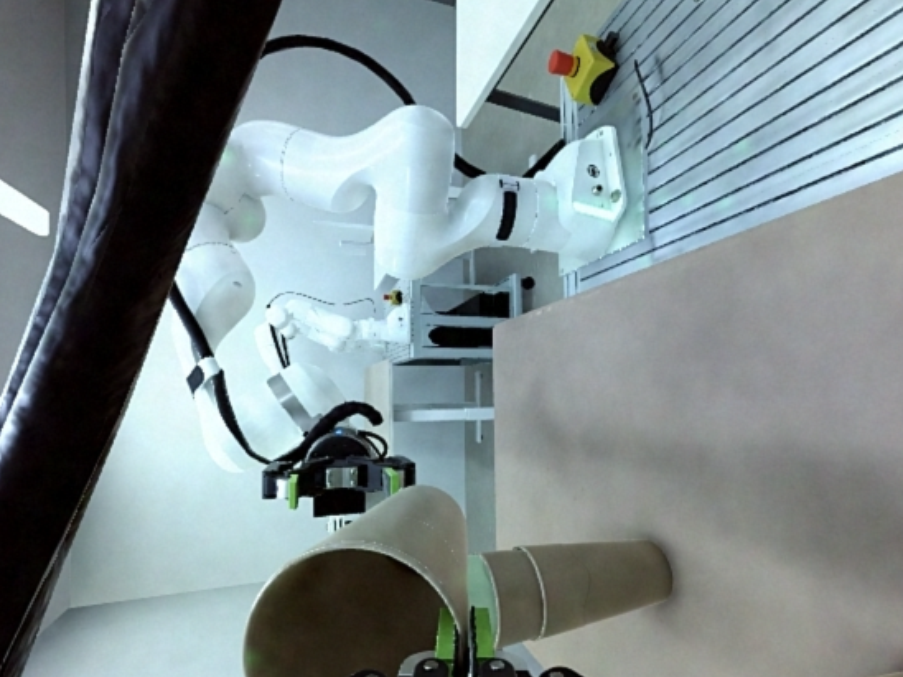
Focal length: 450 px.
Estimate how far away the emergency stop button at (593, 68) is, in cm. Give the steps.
Actual size ~ 11.8 cm
Opposite edges: (548, 68), (619, 68)
Size in pixels = 619 - 548 = 71 px
Distance = focal length * actual size / size in pixels = 450 * 11.8 / 71 = 74.8 cm
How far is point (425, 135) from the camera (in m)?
0.609
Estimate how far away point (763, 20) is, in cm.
52.2
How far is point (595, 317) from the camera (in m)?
0.604
